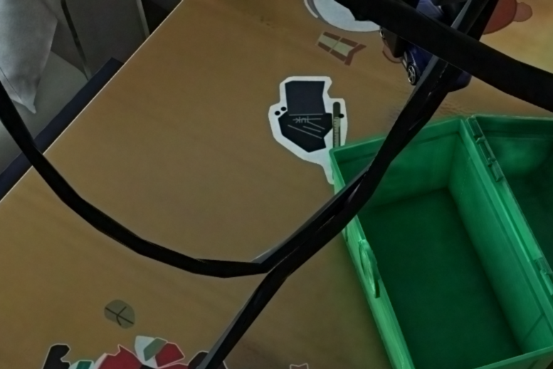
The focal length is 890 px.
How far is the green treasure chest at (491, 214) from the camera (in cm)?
48.2
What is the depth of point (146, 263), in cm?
51.5
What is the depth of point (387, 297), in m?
0.432
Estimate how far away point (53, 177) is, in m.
0.268
